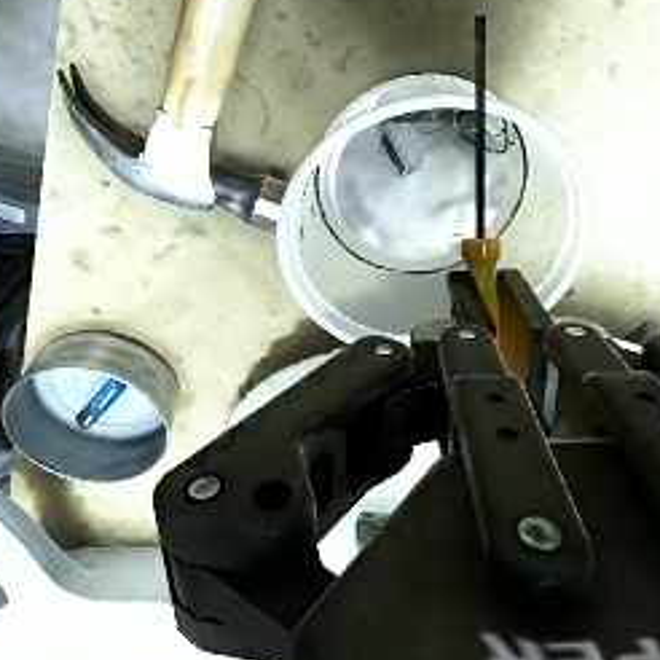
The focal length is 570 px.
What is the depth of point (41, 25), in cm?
108.1
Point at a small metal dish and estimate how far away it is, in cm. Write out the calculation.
Position in the image: (44, 393)
Edge pixels: (14, 384), (171, 426)
Size in pixels = √((171 - 14)² + (426 - 384)²) = 163 px
Real size ≈ 8.8 cm
Distance from the camera = focal length × real size / size in pixels = 570 × 8.8 / 163 = 30.8 cm
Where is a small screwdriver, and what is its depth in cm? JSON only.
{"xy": [478, 258], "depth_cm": 15.9}
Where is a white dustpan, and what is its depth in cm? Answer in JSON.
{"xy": [36, 594], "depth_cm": 43.4}
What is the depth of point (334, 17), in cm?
23.3
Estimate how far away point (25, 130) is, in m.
1.178
